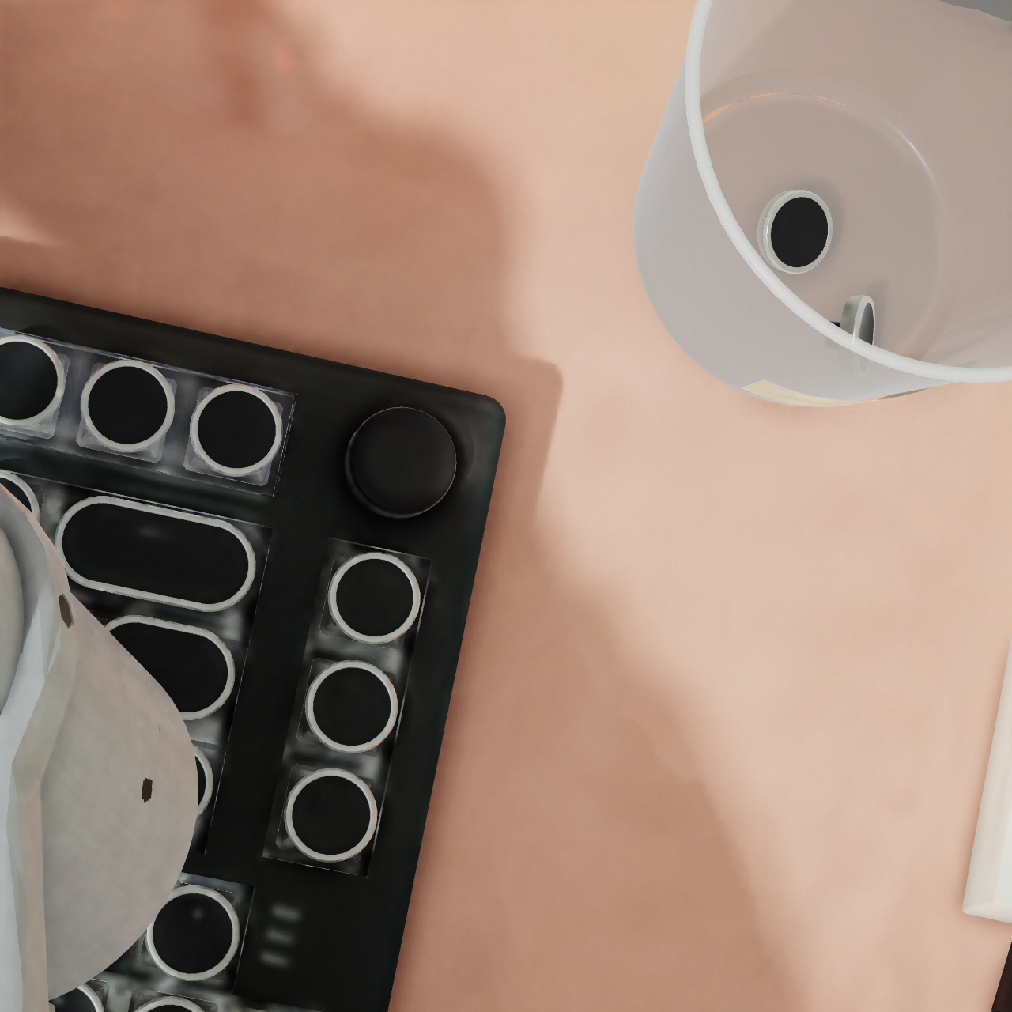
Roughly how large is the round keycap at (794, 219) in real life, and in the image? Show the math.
Real span ≈ 1.6 cm
Edges: (794, 189), (794, 273)
Span in the image = 273 − 189 = 84 px
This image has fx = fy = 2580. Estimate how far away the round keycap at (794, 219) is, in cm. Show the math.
Distance from the camera = focal length × real span / span in the image = 2580 × 1.6 / 84 = 49.1 cm
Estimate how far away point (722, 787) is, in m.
0.499
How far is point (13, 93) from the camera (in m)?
0.494
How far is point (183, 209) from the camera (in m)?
0.497
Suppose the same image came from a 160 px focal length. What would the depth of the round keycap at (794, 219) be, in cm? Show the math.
Distance from the camera = focal length × real span / span in the image = 160 × 1.6 / 84 = 3.0 cm
